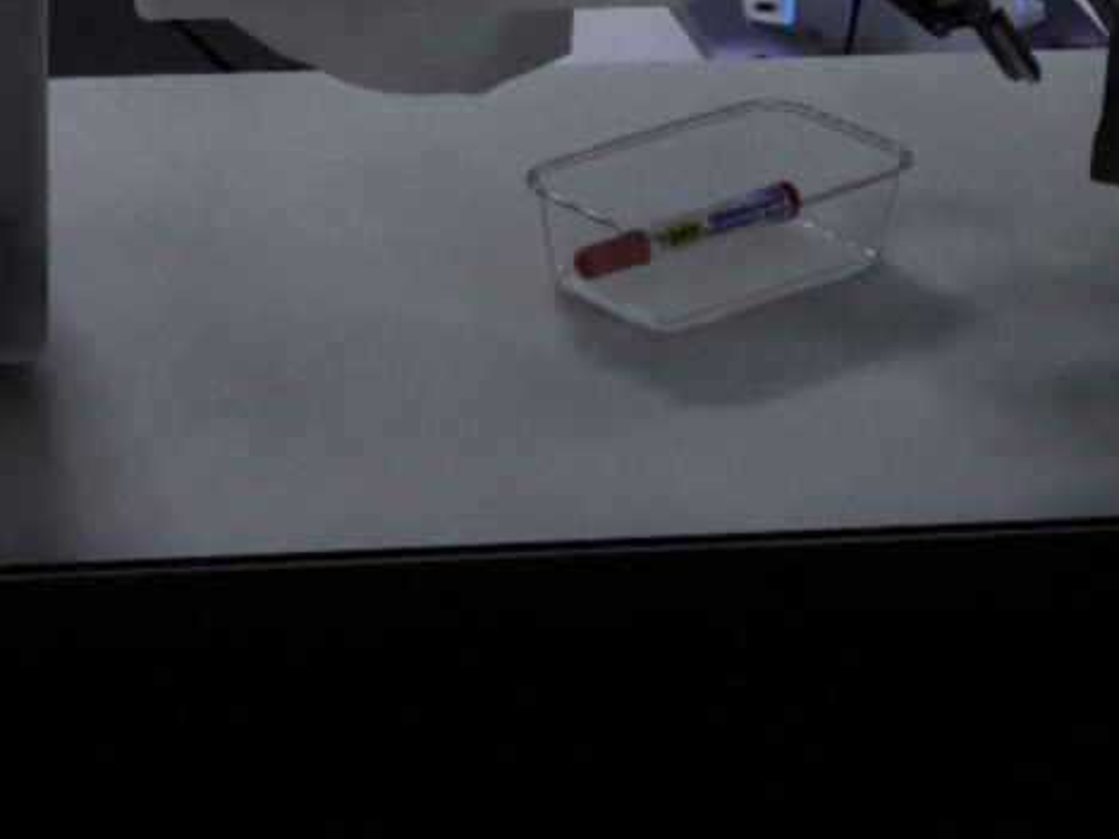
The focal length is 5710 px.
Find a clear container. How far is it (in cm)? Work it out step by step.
Location: (630, 192)
Edge pixels: (547, 264), (910, 157)
Apparent size = sqrt((910 - 547)^2 + (264 - 157)^2) = 378 px
Physical size: about 18.9 cm
Depth = focal length * physical size / apparent size = 5710 * 18.9 / 378 = 285.5 cm
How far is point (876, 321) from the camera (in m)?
2.719
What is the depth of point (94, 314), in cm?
268.4
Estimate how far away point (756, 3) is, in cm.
346.1
